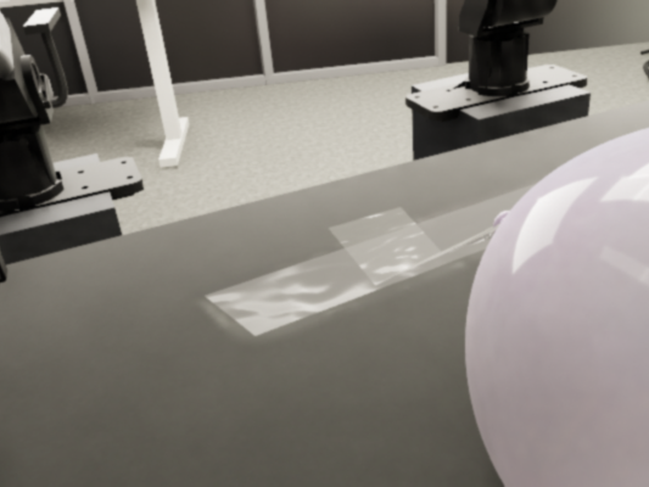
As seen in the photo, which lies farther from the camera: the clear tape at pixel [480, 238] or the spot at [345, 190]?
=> spot at [345, 190]
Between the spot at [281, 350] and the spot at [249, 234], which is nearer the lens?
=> spot at [281, 350]
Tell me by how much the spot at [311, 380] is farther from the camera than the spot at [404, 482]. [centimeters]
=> 6.4
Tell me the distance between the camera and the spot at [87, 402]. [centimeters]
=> 36.4
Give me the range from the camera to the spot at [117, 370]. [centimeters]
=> 38.5
